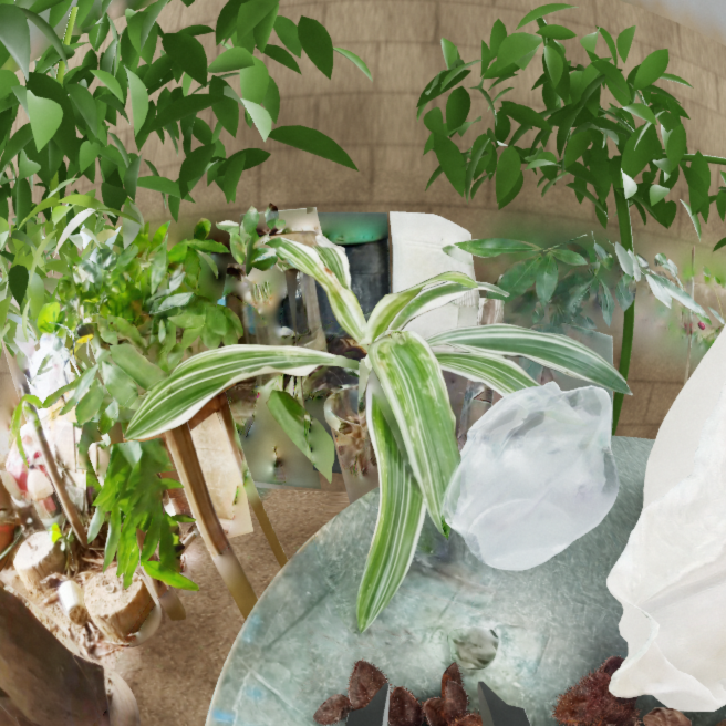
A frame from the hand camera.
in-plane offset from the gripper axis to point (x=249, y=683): left: 143 mm; down: 95 mm
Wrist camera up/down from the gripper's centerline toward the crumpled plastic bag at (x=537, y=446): up
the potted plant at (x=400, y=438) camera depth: 402 mm
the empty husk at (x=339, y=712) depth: 232 mm
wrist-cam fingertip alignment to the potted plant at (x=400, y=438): left: 25 mm; up: 109 mm
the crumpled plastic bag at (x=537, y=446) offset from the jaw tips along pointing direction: 269 mm
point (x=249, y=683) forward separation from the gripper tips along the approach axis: 116 mm
